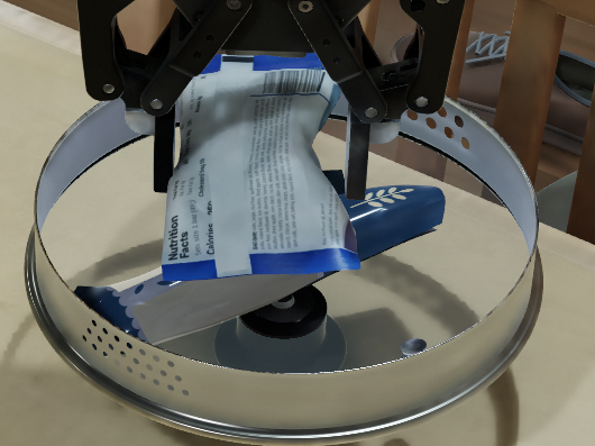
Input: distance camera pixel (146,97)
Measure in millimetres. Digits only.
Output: 970
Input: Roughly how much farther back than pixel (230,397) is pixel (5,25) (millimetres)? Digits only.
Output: 295
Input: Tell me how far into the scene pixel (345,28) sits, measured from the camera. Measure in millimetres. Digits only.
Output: 974
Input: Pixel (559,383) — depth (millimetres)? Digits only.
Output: 1066
